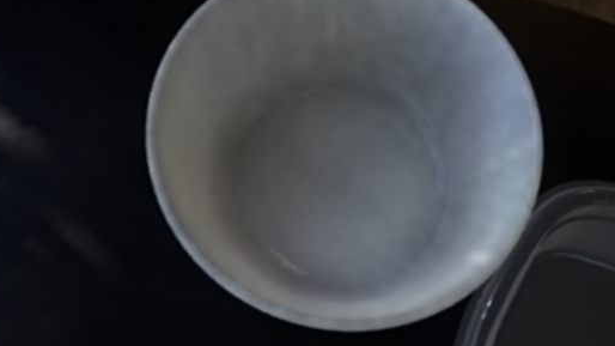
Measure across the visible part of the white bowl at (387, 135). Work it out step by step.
Physical size ≈ 15.9 cm
Edge pixels: (145, 141), (542, 141)
Size in pixels = 542 − 145 = 397 px
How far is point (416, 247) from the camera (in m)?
0.35
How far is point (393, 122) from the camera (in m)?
0.37
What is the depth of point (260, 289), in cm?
28.4
